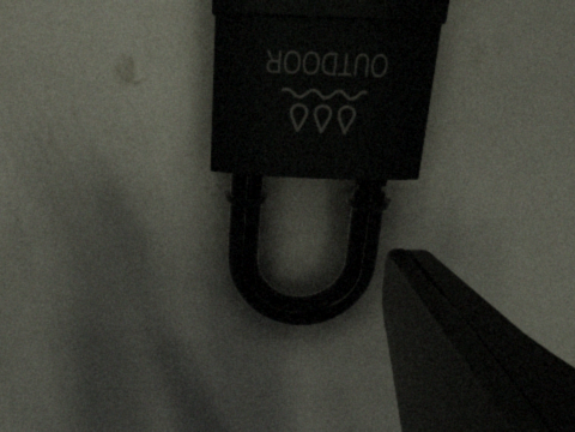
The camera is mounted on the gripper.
* **delta to the black padlock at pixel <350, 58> (gripper frame) (millimetres; positive means right and up and forward):** [+35, +44, +42]
* **delta to the spot at pixel <353, 160> (gripper frame) (millimetres; positive means right and up and forward):** [+38, +19, +39]
* **delta to the spot at pixel <431, 33> (gripper frame) (millimetres; positive means right and up and forward):** [+54, +49, +45]
* **end effector to the spot at pixel <258, 228> axial (millimetres):** 46
